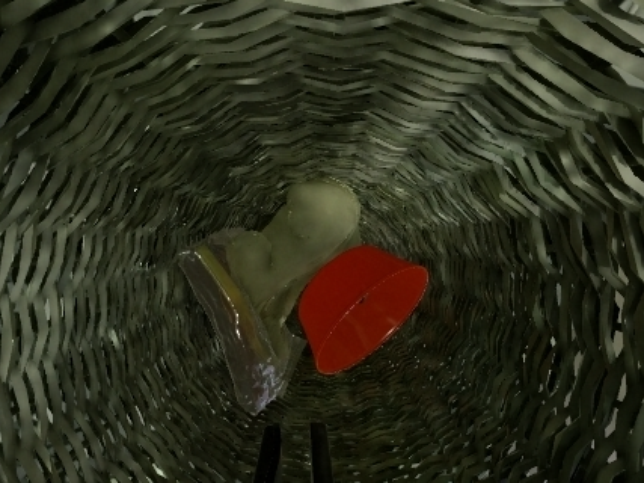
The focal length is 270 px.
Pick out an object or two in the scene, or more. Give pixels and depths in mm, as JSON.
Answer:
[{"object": "red container", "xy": [397, 295], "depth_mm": 276}, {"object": "clear plastic packet", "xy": [248, 363], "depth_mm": 200}]

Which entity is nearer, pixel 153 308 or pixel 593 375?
pixel 593 375

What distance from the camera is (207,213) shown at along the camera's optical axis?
7.64 inches

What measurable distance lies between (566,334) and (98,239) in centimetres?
22.2

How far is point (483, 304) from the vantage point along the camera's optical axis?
0.621ft

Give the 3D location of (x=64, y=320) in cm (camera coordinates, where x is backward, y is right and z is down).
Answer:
(-12.2, -12.5, 3.8)

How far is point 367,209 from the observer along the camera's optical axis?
0.289 m

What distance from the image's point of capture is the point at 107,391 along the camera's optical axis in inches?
5.56

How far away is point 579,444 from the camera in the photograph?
0.392 ft

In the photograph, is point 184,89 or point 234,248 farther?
point 234,248

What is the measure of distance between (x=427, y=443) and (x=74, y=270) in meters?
0.225

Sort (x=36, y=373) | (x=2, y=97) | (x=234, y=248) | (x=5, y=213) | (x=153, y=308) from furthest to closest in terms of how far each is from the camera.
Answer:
1. (x=5, y=213)
2. (x=234, y=248)
3. (x=153, y=308)
4. (x=36, y=373)
5. (x=2, y=97)

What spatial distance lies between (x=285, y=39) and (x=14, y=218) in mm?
117

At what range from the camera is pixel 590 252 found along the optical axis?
0.369ft

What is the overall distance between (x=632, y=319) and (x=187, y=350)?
234 mm

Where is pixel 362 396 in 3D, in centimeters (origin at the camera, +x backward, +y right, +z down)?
(-24.1, 3.3, 13.3)

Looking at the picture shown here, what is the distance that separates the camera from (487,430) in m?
0.157

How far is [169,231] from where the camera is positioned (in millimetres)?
173
